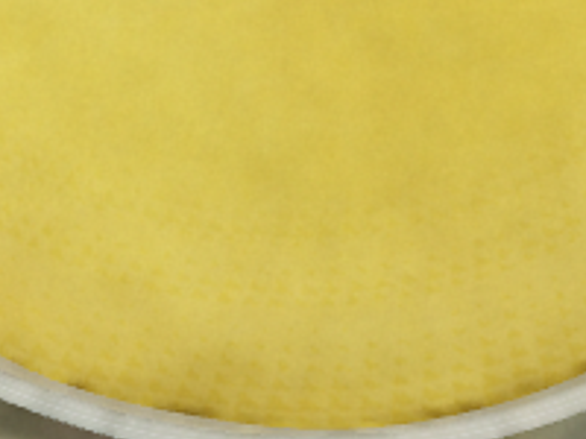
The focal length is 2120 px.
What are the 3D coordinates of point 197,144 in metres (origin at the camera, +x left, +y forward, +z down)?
(0.008, 0.175, -0.006)

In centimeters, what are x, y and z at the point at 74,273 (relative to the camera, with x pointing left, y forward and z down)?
(1.8, 17.2, 0.4)

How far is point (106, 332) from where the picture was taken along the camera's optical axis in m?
0.17

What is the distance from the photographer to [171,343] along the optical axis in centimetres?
16.8

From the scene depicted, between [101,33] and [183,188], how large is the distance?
1.5cm

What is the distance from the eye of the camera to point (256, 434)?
163mm

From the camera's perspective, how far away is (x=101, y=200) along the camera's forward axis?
0.573 feet

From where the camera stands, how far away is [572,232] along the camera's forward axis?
0.17 metres

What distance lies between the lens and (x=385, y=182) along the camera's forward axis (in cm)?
17.1

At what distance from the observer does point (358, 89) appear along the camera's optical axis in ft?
0.58

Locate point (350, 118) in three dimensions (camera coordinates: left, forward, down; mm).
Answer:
(-5, 174, -8)

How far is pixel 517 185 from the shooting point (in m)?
0.17

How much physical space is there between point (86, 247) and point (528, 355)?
37mm

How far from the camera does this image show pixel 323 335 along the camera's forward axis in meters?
0.17
